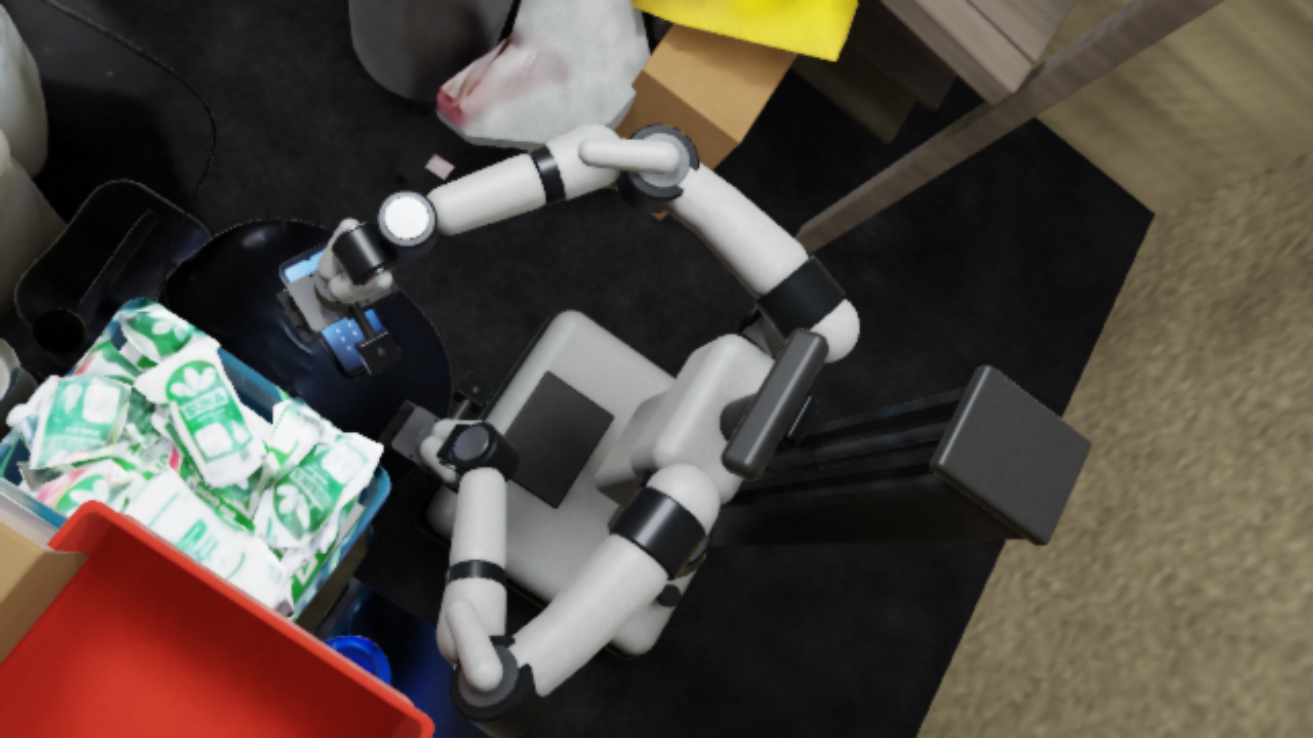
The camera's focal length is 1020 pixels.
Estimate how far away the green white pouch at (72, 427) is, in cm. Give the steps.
Physical size: about 8.7 cm
Opposite edges: (63, 377), (79, 460)
Size in the image = sqrt((79 - 63)^2 + (460 - 377)^2) = 85 px
Depth = focal length * physical size / size in the image = 1020 * 8.7 / 85 = 104.4 cm
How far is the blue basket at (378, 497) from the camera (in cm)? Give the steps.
Physical size: about 16.4 cm
Opposite edges: (309, 604), (387, 471)
Size in the image = sqrt((387 - 309)^2 + (604 - 471)^2) = 154 px
Depth = focal length * physical size / size in the image = 1020 * 16.4 / 154 = 108.6 cm
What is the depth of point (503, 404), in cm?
180.8
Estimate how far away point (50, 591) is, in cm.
88.5
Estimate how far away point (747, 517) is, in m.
1.343
